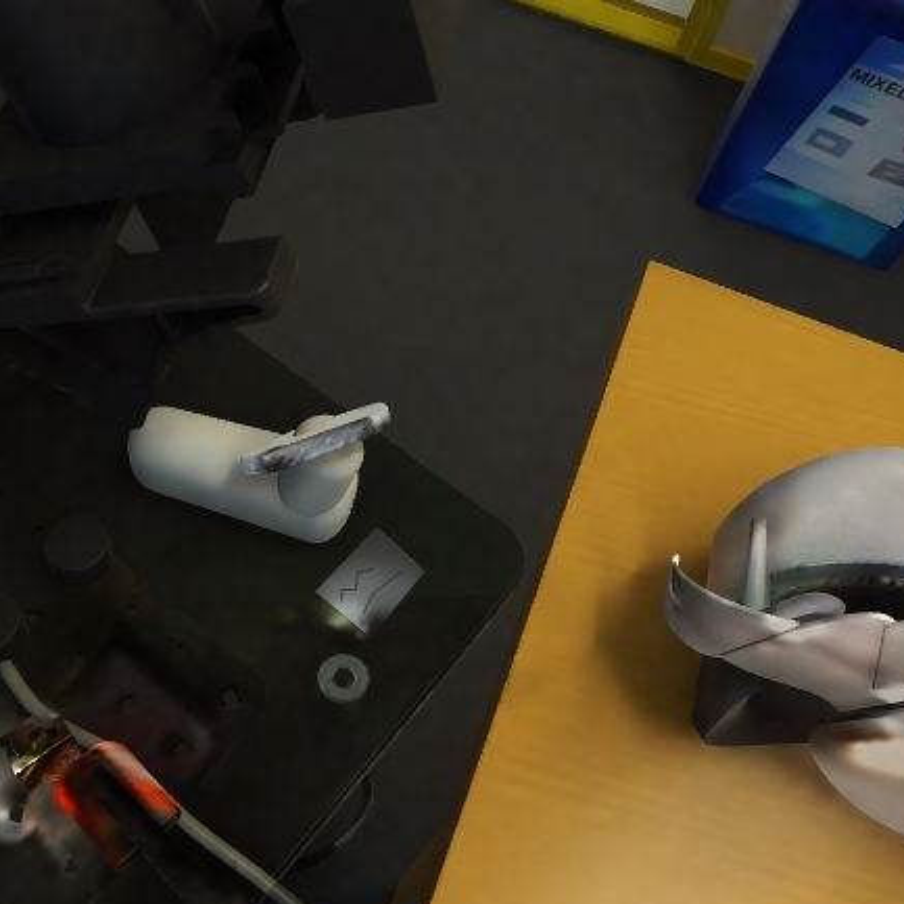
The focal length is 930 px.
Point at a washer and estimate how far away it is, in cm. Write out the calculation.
Pixel: (345, 664)
Opposite edges: (317, 678), (369, 678)
Span in the image = 369 - 317 = 52 px
Actual span ≈ 2.0 cm
Depth = focal length * actual span / span in the image = 930 * 2.0 / 52 = 35.8 cm
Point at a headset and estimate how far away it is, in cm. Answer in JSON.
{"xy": [894, 687], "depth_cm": 27.1}
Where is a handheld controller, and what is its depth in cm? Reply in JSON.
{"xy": [264, 468], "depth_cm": 33.2}
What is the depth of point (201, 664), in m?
0.342
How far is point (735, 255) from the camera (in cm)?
197.9
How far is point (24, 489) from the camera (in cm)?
37.2
